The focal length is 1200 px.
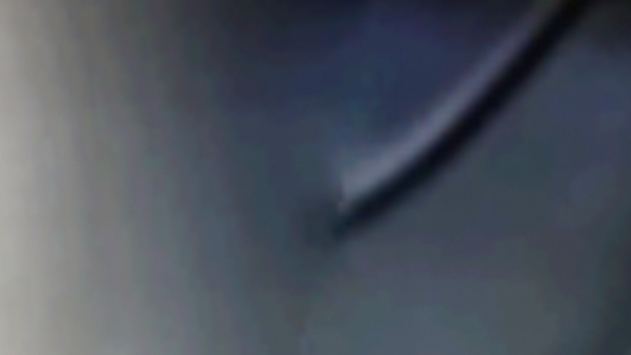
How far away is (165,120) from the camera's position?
3.56 inches

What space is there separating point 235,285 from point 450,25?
26 millimetres

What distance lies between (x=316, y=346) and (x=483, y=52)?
2.6 cm

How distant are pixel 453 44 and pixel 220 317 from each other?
0.090 ft

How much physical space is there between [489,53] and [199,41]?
0.022 meters

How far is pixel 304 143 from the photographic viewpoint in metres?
0.091

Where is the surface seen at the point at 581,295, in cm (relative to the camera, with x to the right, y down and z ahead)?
(2.1, 0.9, 9.5)

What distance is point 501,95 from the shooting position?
0.304 ft

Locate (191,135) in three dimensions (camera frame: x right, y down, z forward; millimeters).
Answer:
(-9, -3, 91)

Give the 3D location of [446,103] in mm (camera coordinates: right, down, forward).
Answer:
(10, -6, 92)

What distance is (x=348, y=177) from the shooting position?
92 mm

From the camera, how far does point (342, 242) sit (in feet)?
0.303

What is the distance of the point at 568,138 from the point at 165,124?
0.031m

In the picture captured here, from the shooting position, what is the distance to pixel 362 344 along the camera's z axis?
3.68 inches

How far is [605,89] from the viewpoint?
0.094 metres

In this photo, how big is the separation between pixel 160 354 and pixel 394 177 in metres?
0.023

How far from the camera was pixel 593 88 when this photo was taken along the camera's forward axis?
0.094 metres

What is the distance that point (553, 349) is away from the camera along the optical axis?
0.095 meters
